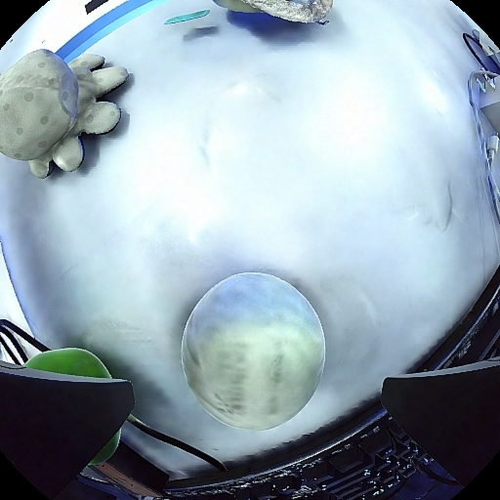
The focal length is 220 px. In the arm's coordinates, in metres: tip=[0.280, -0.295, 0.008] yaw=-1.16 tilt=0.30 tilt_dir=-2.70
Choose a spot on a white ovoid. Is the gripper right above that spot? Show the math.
White ovoid: pixel (237, 328)
Going straight down, the gripper lands at: (259, 394)
Offset right in the image ≈ -0.007 m
Offset up in the image ≈ 0.022 m
Image right, in the arm's axes = (cos(yaw), sin(yaw)) = (cos(-1.16), sin(-1.16)) = (0.399, -0.917)
Image up, in the arm's axes = (-sin(yaw), cos(yaw)) = (0.917, 0.399)
Move = offset right × image right + offset up × image up = -0.007 × (0.399, -0.917) + 0.022 × (0.917, 0.399) = (0.017, 0.015) m
Goal = tip + move = (0.280, -0.295) + (0.017, 0.015) = (0.297, -0.280) m
Length of the move = √(0.017² + 0.015²) = 0.023 m
Lined up (within 0.02 m)? 0.023 ≥ 0.02, so no
